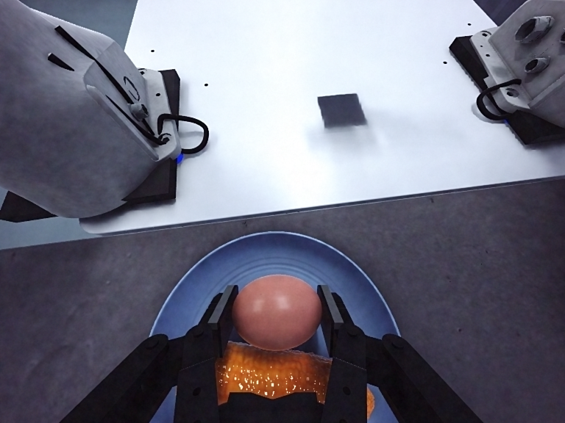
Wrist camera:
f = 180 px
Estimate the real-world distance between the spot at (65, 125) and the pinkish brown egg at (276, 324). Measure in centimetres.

20.4

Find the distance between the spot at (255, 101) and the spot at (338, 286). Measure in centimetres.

26.3

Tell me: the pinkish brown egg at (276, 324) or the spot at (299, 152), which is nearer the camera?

pinkish brown egg at (276, 324)

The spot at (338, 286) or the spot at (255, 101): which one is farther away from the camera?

spot at (255, 101)

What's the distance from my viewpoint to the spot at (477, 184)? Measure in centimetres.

21.1

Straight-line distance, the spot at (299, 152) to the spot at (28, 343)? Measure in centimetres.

32.6

